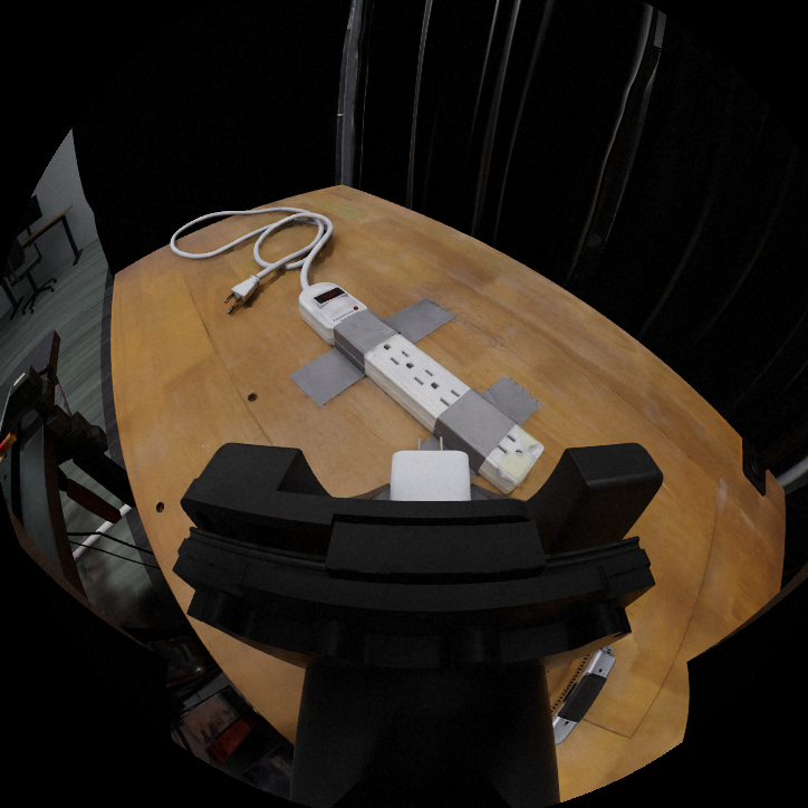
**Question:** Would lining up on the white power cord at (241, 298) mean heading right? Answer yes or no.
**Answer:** no

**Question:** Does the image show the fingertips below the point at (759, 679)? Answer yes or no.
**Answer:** no

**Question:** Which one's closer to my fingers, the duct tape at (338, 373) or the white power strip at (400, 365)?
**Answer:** the white power strip

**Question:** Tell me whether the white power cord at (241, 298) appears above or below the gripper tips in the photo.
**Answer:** above

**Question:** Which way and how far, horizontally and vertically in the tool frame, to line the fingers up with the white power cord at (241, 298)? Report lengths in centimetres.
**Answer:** 22.2 centimetres to the left / 6.3 centimetres up

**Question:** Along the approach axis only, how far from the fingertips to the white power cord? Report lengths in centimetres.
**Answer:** about 20.6 centimetres

